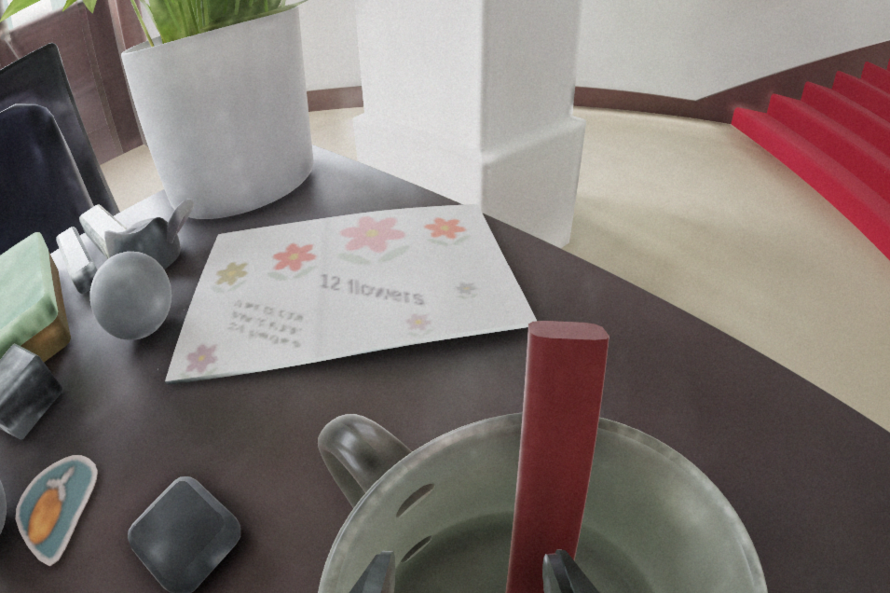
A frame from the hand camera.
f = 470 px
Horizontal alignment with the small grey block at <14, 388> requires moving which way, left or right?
left
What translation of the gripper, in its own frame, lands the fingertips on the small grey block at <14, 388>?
It's 26.1 centimetres left, 2.4 centimetres down and 10.8 centimetres forward in the gripper's frame.
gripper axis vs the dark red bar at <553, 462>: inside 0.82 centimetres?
No.
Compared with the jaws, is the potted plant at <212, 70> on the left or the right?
Pretty sure it's left.
